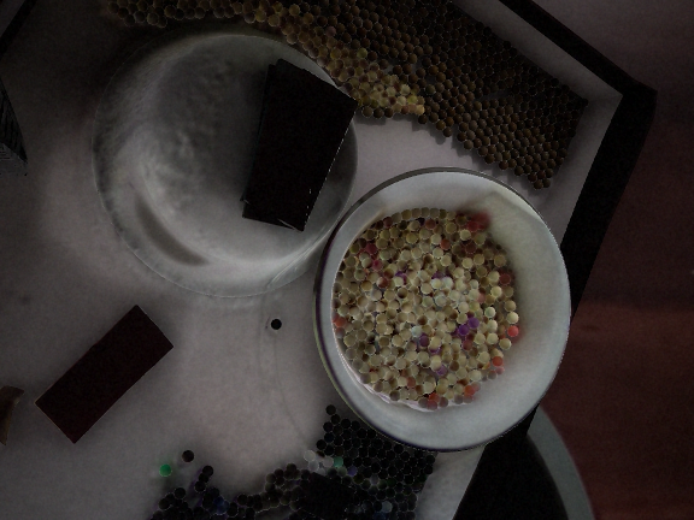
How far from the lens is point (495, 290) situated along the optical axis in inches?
14.82

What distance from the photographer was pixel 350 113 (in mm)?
334

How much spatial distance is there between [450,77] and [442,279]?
0.309ft

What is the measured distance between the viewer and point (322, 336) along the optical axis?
12.80 inches

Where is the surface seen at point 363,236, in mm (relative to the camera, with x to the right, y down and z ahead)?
(7, -10, 362)

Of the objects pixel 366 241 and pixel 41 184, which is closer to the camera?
pixel 41 184

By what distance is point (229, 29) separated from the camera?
14.14 inches

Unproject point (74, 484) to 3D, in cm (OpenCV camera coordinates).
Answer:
(-10.1, 8.3, 33.0)

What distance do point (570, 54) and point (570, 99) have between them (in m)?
0.027

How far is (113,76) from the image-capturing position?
34.0 cm

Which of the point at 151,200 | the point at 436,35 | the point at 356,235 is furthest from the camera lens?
the point at 436,35

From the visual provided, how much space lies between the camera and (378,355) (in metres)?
0.353

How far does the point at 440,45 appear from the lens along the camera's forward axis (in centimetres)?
39.7

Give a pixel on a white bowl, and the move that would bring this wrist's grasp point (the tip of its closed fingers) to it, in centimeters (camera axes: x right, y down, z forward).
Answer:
(536, 317), offset (14.5, -0.2, 17.4)

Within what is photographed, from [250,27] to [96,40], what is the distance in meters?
0.062

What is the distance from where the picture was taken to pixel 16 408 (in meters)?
0.323

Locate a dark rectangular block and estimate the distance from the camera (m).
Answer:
(290, 114), 0.319 m

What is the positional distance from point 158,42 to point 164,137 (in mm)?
56

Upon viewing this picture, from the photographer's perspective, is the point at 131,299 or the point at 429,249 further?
the point at 429,249
